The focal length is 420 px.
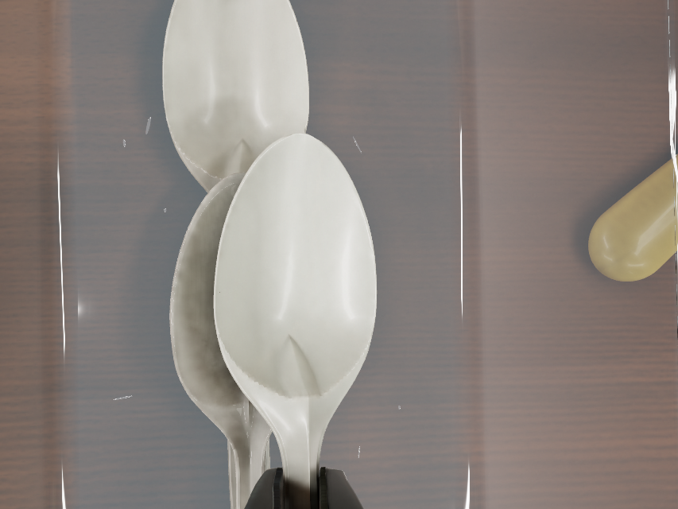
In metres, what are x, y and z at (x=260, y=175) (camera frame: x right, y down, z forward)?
(-0.017, -0.017, 0.090)

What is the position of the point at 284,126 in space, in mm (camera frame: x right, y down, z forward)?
(-15, -34, 113)

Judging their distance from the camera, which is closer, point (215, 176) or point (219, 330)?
point (219, 330)

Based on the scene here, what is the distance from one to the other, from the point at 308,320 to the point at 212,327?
24 millimetres

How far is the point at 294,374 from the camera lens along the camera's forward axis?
0.09 m

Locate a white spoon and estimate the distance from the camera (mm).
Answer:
[304, 272], 100 mm

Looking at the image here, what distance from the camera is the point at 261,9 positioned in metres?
0.11

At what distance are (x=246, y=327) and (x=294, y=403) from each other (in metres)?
0.02

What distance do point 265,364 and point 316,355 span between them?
0.041 feet

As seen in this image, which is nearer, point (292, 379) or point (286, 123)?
point (292, 379)

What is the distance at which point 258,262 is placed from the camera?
94 millimetres

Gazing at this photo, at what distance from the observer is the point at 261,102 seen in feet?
0.38

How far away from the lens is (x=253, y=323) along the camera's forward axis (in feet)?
0.30

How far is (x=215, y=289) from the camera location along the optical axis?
83mm

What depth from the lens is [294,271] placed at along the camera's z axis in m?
0.10

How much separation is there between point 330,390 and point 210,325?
34 mm

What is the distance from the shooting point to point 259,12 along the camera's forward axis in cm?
10.6
